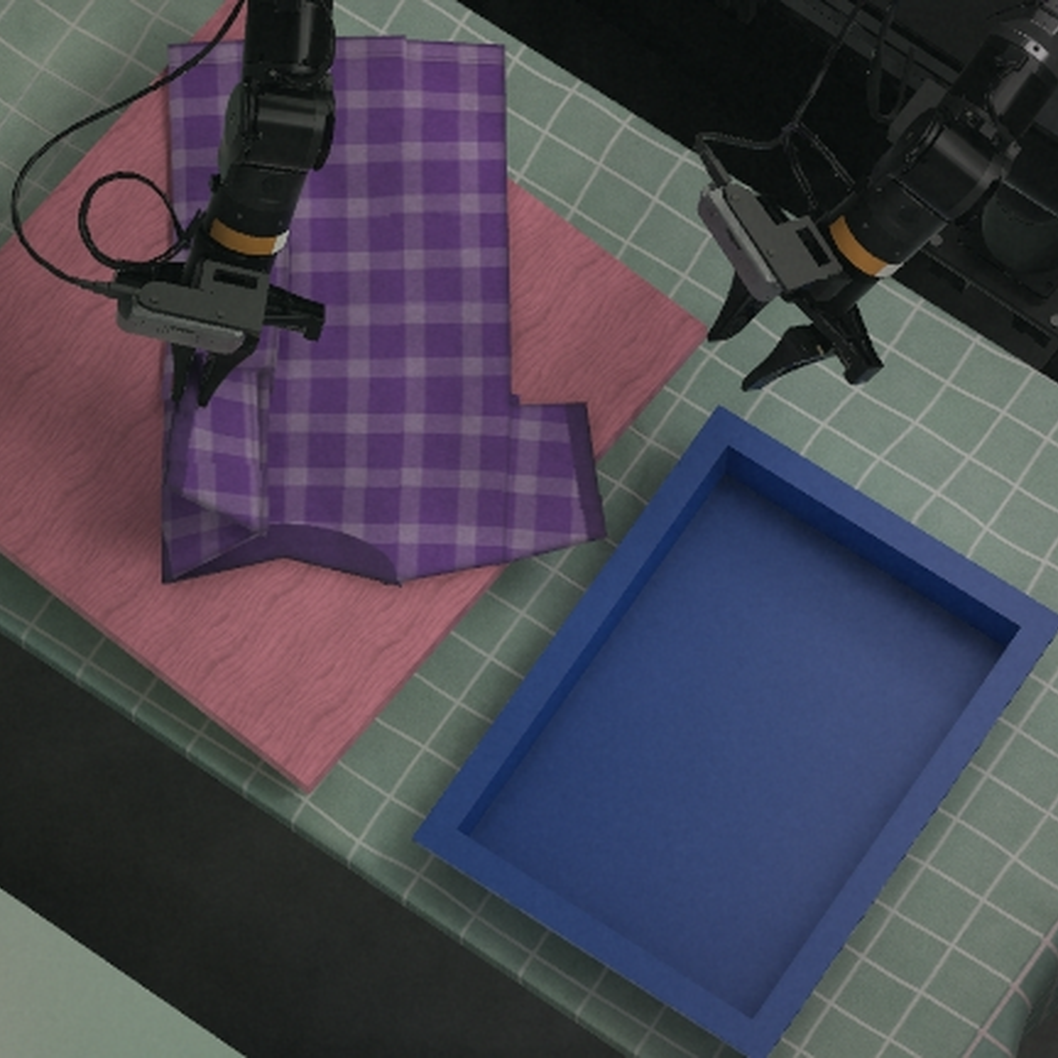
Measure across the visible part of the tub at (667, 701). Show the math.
Real size ≈ 38.2 cm
Edge pixels: (586, 952), (889, 509)
Apparent size = √((889 − 586)² + (952 − 509)²) = 537 px
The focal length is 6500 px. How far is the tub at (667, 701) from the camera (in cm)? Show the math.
Distance = focal length × real size / apparent size = 6500 × 38.2 / 537 = 462.4 cm
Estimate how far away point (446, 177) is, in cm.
458.0
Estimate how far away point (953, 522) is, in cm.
457.5
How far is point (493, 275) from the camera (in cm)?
455.3
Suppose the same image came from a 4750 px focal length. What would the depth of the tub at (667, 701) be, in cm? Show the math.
Distance = focal length × real size / apparent size = 4750 × 38.2 / 537 = 337.9 cm
